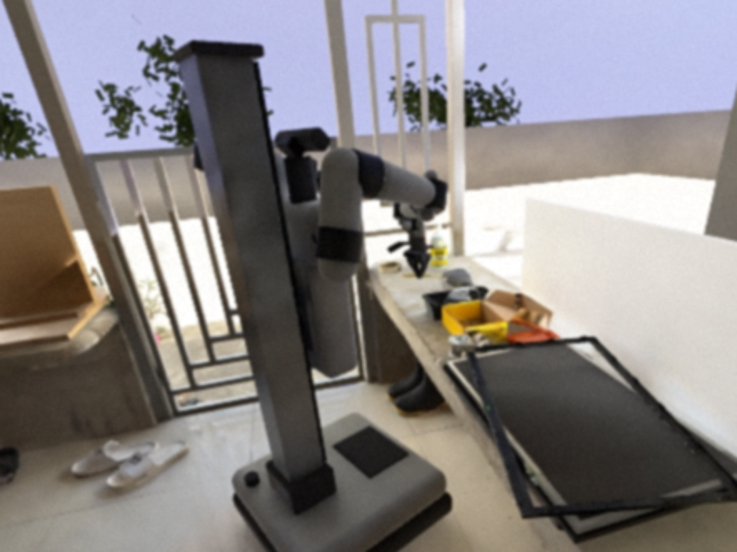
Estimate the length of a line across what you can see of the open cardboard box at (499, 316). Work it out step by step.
Real span ≈ 29.7 cm
Endpoints: (441, 316), (553, 316)
Apparent span = 553 − 441 = 112 px
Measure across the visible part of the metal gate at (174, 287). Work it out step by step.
Real span ≈ 106.5 cm
Endpoints: (137, 150), (209, 410)
Apparent span = √((209 − 137)² + (410 − 150)²) = 270 px
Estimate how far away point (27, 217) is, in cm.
137.0
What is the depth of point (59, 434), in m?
1.781
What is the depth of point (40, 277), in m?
1.443
